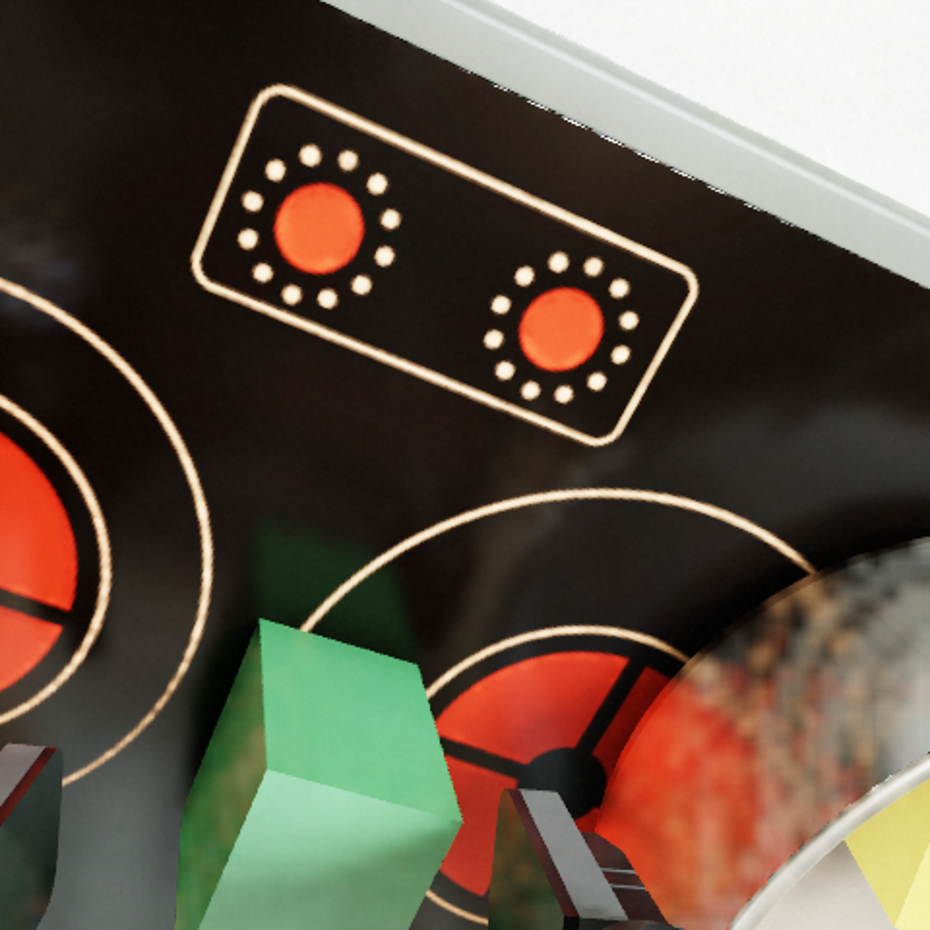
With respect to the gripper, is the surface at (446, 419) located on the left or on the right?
right

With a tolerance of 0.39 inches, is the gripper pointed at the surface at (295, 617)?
No

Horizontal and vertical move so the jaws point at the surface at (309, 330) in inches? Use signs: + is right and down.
[0.2, -2.7]

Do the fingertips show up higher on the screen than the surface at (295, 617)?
No

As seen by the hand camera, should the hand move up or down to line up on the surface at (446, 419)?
up

